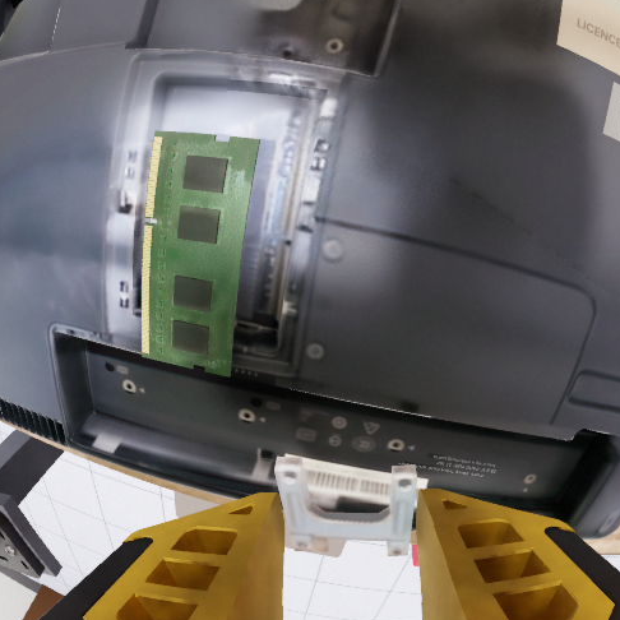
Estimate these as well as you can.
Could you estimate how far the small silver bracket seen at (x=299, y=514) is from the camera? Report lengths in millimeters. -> 86
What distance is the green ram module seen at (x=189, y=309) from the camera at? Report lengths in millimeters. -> 113
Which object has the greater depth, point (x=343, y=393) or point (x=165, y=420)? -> point (x=165, y=420)
